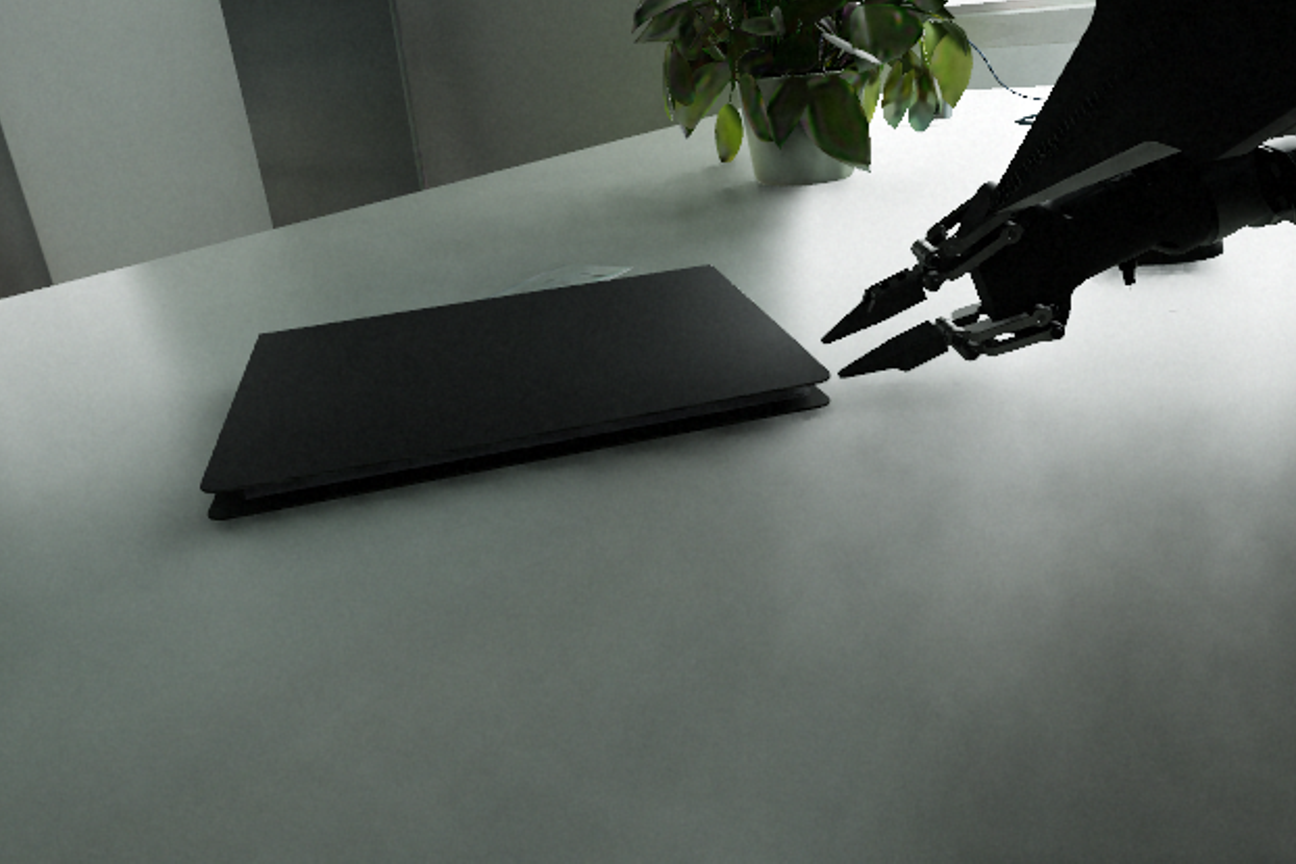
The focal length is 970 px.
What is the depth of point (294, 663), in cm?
35.1
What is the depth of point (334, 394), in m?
0.551
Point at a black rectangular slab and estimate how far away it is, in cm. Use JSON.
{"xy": [278, 438], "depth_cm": 50.3}
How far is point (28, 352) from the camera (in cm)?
78.4
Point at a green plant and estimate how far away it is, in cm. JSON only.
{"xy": [780, 28], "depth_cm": 106.1}
